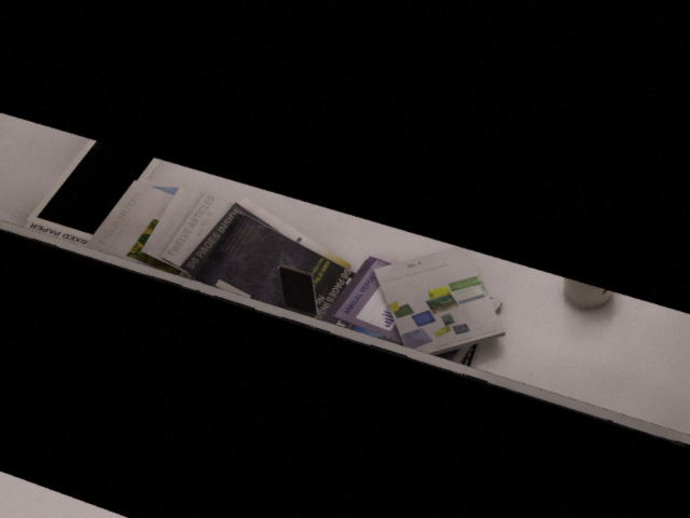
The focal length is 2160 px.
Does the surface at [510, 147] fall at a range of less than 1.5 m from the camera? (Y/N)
N.
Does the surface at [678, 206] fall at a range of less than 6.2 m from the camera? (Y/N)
Y.
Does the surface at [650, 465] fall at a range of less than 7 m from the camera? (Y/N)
Y.
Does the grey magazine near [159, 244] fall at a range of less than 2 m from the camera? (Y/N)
N.
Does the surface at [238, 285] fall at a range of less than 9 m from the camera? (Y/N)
Y.
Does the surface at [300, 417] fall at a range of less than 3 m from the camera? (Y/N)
N.
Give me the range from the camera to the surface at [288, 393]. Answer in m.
4.57 m.
